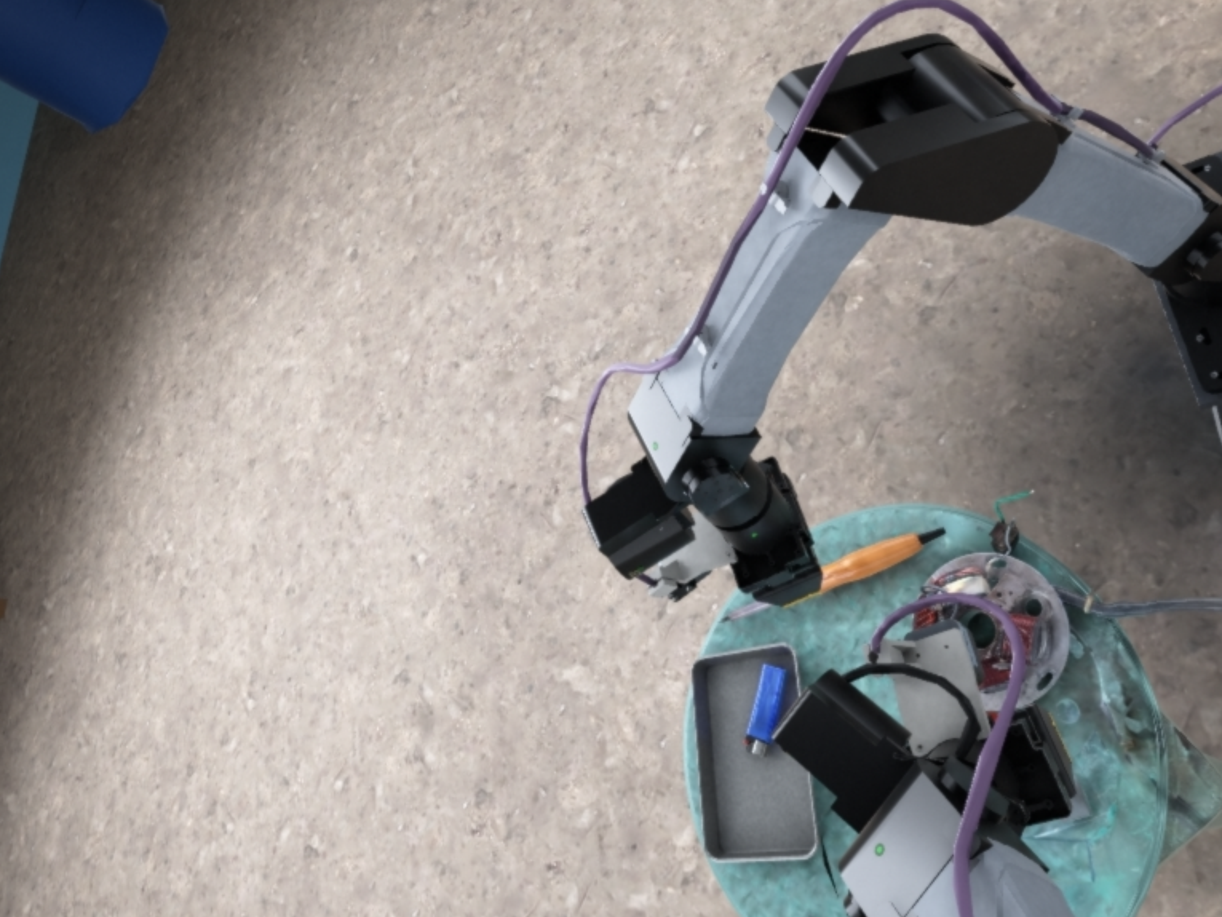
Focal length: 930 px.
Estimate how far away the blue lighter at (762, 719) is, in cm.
83.6
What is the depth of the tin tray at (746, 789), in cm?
80.8
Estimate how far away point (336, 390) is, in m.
2.226
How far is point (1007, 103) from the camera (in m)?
0.470
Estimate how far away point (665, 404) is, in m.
0.599
